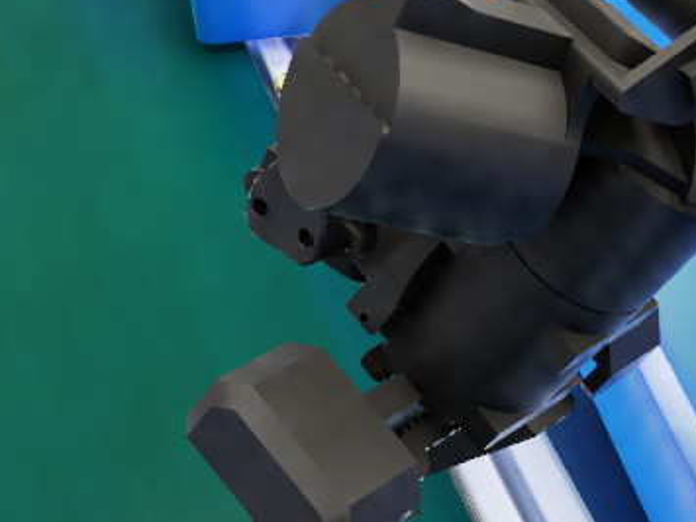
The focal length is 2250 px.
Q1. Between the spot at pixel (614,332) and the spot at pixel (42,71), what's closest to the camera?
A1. The spot at pixel (614,332).

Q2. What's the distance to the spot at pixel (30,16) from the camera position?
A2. 1.262 metres.

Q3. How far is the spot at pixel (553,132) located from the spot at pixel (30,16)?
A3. 0.722 metres.

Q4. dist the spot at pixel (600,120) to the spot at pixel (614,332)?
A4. 0.077 metres.

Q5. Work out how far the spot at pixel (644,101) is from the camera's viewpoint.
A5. 0.575 metres.

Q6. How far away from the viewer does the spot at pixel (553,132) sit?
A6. 0.586 metres.

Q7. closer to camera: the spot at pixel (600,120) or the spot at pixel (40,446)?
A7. The spot at pixel (600,120).

